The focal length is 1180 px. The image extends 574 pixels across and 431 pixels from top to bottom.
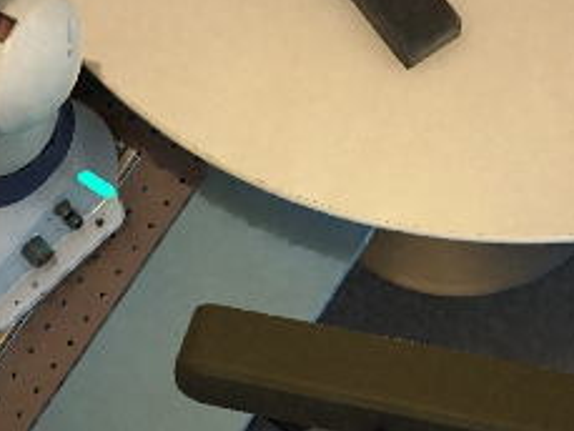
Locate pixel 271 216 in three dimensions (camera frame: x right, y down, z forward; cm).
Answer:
(-1.4, 0.1, 108.1)

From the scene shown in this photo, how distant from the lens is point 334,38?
89.6 cm

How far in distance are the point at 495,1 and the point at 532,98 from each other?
0.08m

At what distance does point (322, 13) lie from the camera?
2.962 ft

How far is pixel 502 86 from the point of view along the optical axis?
873mm

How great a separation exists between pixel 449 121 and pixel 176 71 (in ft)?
0.69

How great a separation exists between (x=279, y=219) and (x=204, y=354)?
0.61 m

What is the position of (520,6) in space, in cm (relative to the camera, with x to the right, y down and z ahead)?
(17.5, -15.7, 88.8)

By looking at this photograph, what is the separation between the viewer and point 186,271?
3.525 feet

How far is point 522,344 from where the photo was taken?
6.251ft

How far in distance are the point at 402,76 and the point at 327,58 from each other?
0.192 ft

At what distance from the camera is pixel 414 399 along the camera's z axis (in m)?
0.45

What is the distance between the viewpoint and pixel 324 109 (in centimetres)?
88.1

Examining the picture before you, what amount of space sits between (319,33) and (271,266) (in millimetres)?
254

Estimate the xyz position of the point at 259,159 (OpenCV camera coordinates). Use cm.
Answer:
(-2.0, -4.2, 87.6)

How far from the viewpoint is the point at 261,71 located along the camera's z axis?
0.90 metres

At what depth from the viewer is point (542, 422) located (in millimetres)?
445
